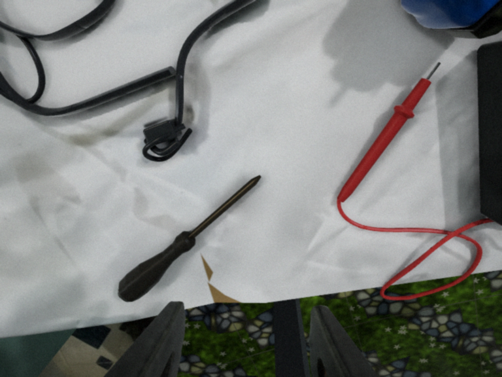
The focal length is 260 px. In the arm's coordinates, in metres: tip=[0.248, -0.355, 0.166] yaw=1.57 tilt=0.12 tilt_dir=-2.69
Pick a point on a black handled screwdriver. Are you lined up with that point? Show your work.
Black handled screwdriver: pixel (138, 288)
Going straight down, the gripper lands at: (258, 191)
Error right in the image ≈ -0.097 m
Error up in the image ≈ -0.086 m
Image right, in the arm's axes = (cos(yaw), sin(yaw)) = (cos(1.57), sin(1.57)) = (0.001, 1.000)
Image up, in the arm's axes = (-sin(yaw), cos(yaw)) = (-1.000, 0.001)
Move = error right × image right + error up × image up = -0.097 × (0.001, 1.000) + (-0.086) × (-1.000, 0.001) = (0.086, -0.097) m
New position = tip + move = (0.248, -0.355) + (0.086, -0.097) = (0.334, -0.452) m
Distance to move = √(0.086² + (-0.097)²) = 0.130 m
Lined up (within 0.02 m)? 0.130 ≥ 0.02, so no
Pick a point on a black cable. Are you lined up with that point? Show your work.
Black cable: pixel (170, 133)
Going straight down, the gripper lands at: (258, 191)
Error right in the image ≈ -0.064 m
Error up in the image ≈ 0.044 m
Image right, in the arm's axes = (cos(yaw), sin(yaw)) = (cos(1.57), sin(1.57)) = (0.001, 1.000)
Image up, in the arm's axes = (-sin(yaw), cos(yaw)) = (-1.000, 0.001)
Move = error right × image right + error up × image up = -0.064 × (0.001, 1.000) + 0.044 × (-1.000, 0.001) = (-0.044, -0.064) m
New position = tip + move = (0.248, -0.355) + (-0.044, -0.064) = (0.204, -0.419) m
Distance to move = √((-0.044)² + (-0.064)²) = 0.078 m
Lined up (within 0.02 m)? 0.078 ≥ 0.02, so no
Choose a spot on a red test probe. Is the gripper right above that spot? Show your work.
Red test probe: pixel (408, 106)
Going straight down, the gripper lands at: (258, 191)
Error right in the image ≈ 0.092 m
Error up in the image ≈ 0.070 m
Image right, in the arm's axes = (cos(yaw), sin(yaw)) = (cos(1.57), sin(1.57)) = (0.001, 1.000)
Image up, in the arm's axes = (-sin(yaw), cos(yaw)) = (-1.000, 0.001)
Move = error right × image right + error up × image up = 0.092 × (0.001, 1.000) + 0.070 × (-1.000, 0.001) = (-0.070, 0.092) m
New position = tip + move = (0.248, -0.355) + (-0.070, 0.092) = (0.178, -0.263) m
Distance to move = √((-0.070)² + 0.092²) = 0.116 m
Lined up (within 0.02 m)? 0.116 ≥ 0.02, so no
